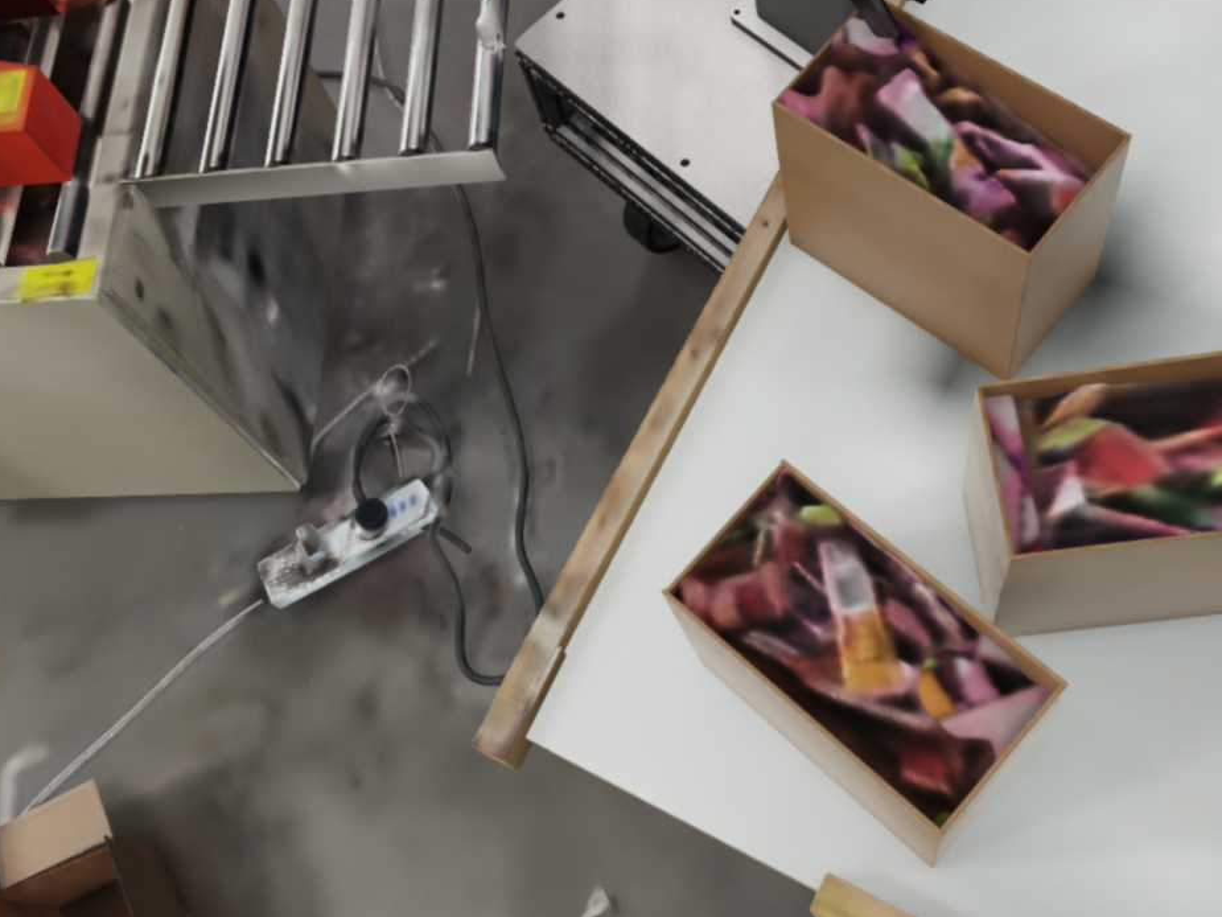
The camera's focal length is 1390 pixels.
Not the length, the width: how wide is the white power strip? Reply in plain English.
It measures about 0.07 m.
Work out how long the white power strip is. Reply in plain English.
Approximately 0.24 m.
